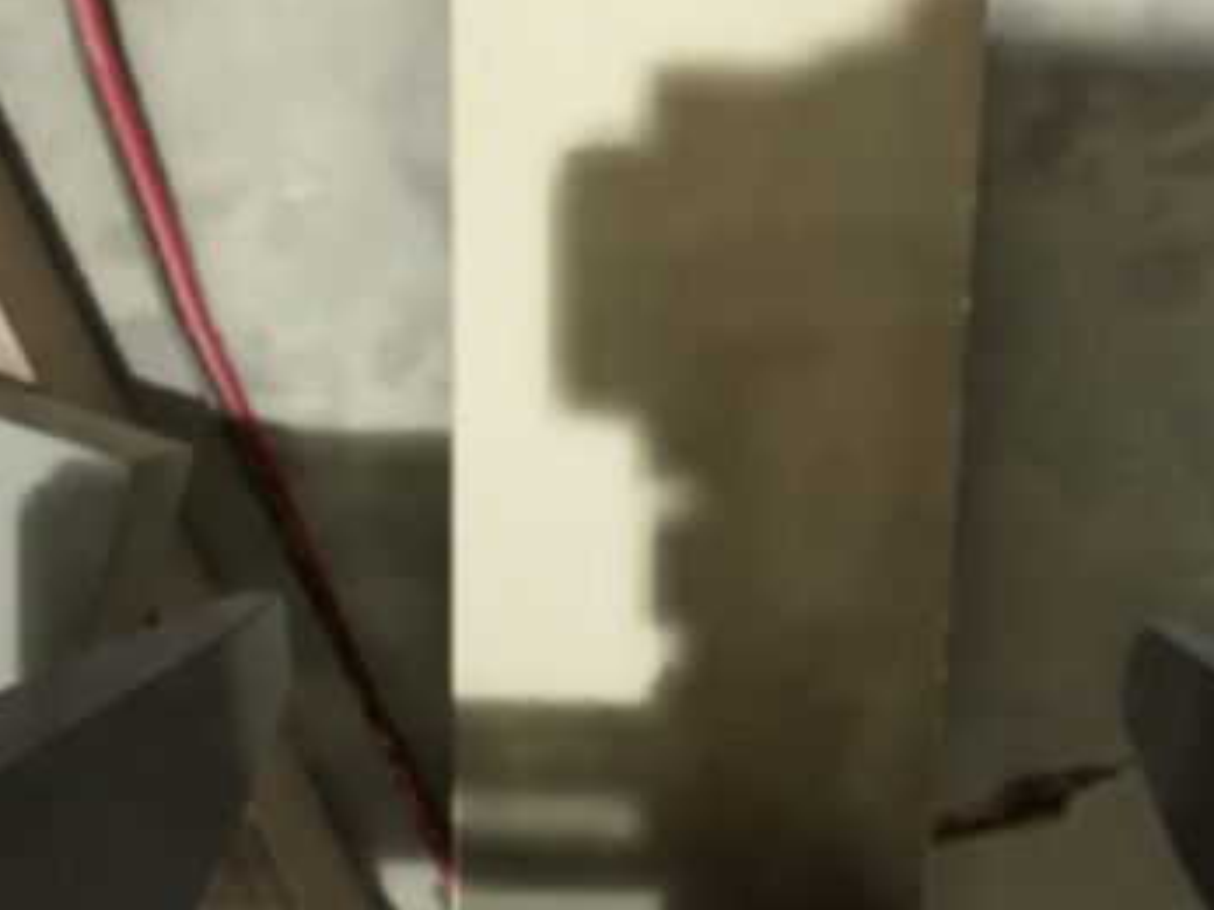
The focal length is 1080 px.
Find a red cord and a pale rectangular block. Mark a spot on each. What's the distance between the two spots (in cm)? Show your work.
Red cord: at (271, 491), depth ≈ 16.1 cm
Pale rectangular block: at (659, 138), depth ≈ 12.2 cm
Gap in the image plane ≈ 6.9 cm
Depth gap = 16.1 - 12.2 = 3.9 cm
Total distance = sqrt(gap in the image plane^2 + depth gap^2) = sqrt(6.9^2 + 3.9^2) = 7.9 cm
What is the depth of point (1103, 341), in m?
0.158
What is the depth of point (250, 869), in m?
0.151
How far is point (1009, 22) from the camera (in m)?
0.152
